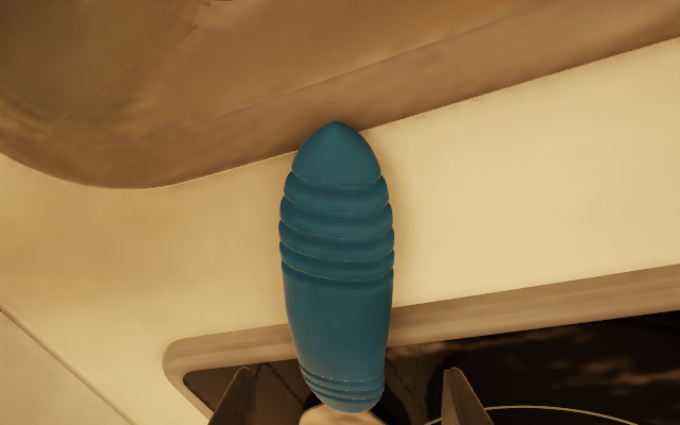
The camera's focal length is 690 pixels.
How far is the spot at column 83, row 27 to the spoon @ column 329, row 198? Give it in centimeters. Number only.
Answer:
8.2
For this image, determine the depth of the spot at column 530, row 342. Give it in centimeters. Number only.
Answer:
15.4
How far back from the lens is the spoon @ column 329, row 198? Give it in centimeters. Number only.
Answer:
12.1
